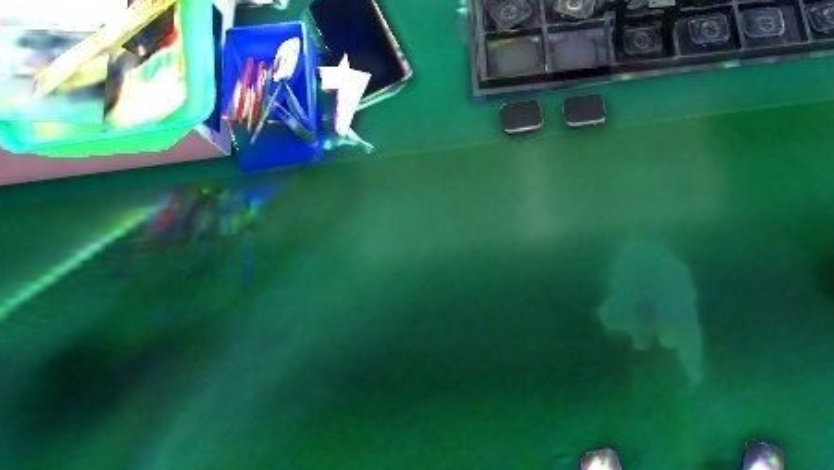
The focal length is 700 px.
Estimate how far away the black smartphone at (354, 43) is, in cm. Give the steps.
Real span ≈ 8.0 cm
Edges: (331, 57), (388, 25)
Apparent span = √((388 − 331)² + (57 − 25)²) = 65 px
Distance from the camera = focal length × real span / apparent span = 700 × 8.0 / 65 = 86.2 cm
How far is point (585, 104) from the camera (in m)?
0.814
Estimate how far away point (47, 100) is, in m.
0.675
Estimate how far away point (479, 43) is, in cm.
84.5
